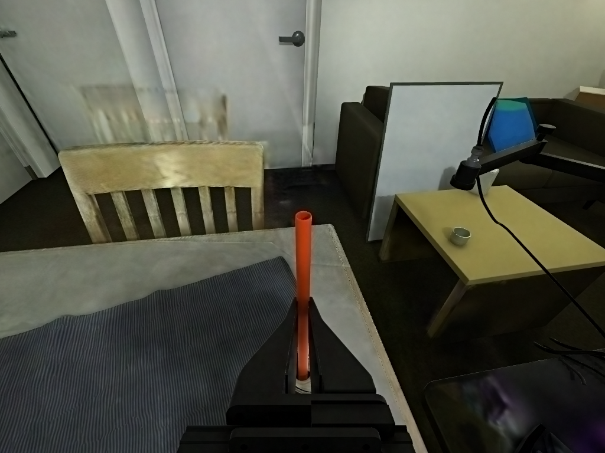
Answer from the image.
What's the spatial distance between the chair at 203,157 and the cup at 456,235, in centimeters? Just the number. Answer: 89.8
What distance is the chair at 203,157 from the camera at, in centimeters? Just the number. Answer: 60.1
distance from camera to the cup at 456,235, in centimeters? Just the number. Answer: 98.1
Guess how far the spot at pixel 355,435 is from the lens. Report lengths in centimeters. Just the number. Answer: 8.7
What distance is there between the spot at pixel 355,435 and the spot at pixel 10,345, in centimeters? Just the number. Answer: 50.6
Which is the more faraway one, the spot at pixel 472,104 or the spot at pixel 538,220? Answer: spot at pixel 472,104
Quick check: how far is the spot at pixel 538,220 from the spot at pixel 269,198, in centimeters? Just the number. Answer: 156.9
